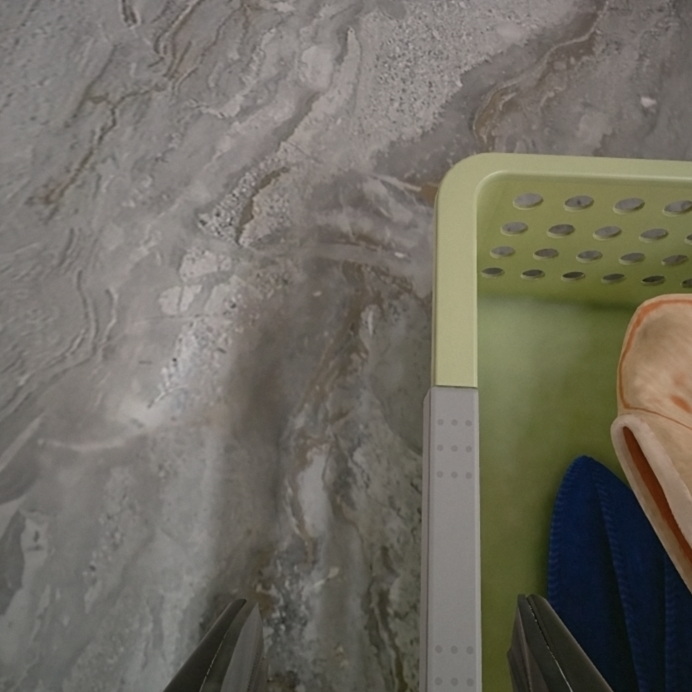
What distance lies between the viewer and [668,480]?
0.405 feet

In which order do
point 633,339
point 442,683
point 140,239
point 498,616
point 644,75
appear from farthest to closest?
point 644,75
point 140,239
point 498,616
point 633,339
point 442,683

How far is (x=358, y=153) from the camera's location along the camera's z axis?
0.258 metres

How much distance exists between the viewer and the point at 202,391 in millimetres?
229

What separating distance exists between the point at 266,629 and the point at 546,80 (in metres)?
0.254

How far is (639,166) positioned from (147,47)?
22.1 centimetres

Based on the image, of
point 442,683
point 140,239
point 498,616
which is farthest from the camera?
point 140,239

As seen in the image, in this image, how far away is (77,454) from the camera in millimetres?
222

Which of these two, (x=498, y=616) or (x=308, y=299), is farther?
(x=308, y=299)

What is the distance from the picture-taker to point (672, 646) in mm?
180

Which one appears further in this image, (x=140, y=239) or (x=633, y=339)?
(x=140, y=239)

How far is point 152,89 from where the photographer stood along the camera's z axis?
268 millimetres

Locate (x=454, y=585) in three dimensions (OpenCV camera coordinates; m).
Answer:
(0.024, 0.052, 0.130)

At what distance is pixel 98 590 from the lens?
0.209 meters

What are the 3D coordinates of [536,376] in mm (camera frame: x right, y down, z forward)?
(73, 12, 227)

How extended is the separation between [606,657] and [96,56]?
0.312m

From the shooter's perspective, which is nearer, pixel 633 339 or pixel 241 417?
pixel 633 339

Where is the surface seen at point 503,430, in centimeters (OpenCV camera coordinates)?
(5.8, 3.1, 22.1)

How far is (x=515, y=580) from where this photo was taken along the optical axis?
0.206 meters

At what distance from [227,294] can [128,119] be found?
0.094m

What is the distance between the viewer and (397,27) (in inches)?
10.94

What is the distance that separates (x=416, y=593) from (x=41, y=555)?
0.129 m

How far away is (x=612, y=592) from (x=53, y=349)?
21.7 cm
